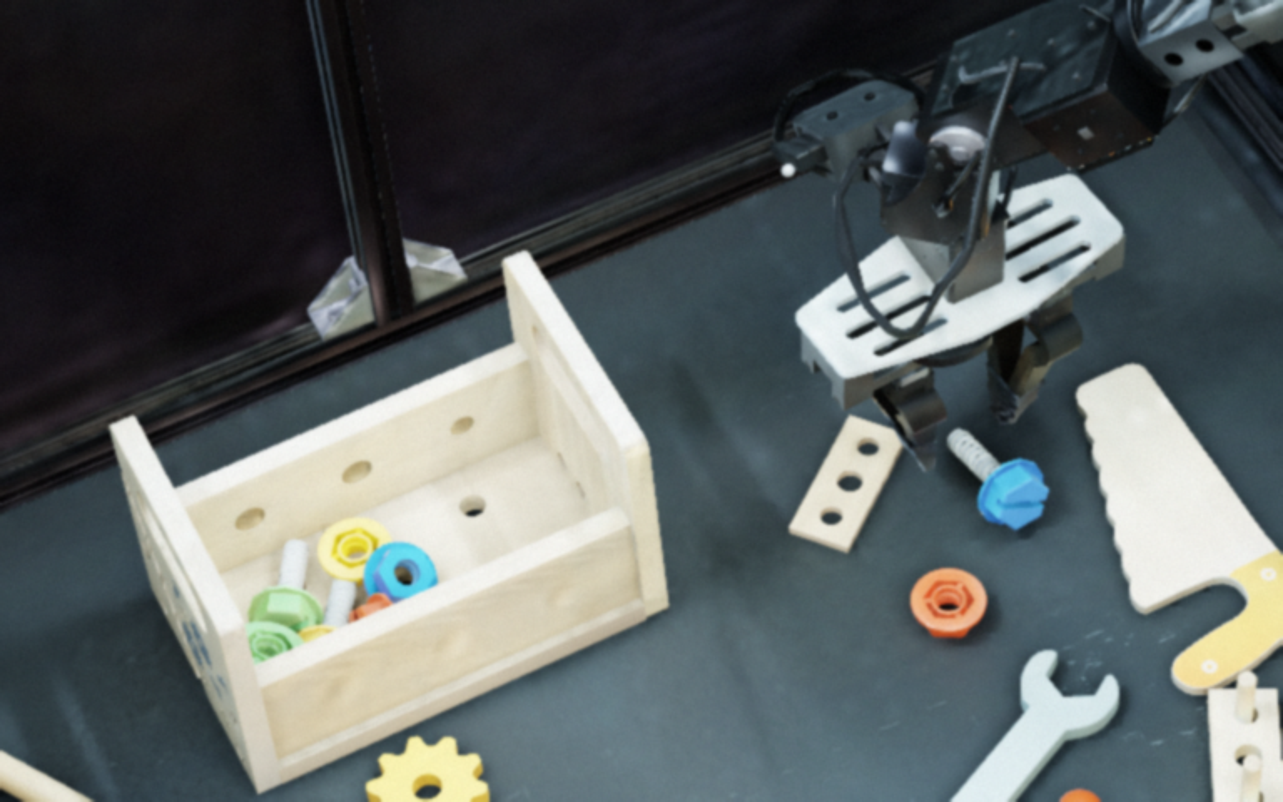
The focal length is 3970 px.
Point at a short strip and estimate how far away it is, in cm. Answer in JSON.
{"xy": [837, 463], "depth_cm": 185.2}
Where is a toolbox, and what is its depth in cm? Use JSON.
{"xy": [580, 553], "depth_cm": 175.7}
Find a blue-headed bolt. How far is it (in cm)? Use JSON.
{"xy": [1016, 487], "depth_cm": 180.5}
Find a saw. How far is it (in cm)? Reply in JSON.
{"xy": [1205, 530], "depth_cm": 181.4}
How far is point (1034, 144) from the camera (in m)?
1.631
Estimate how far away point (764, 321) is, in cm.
191.3
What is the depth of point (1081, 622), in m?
1.796
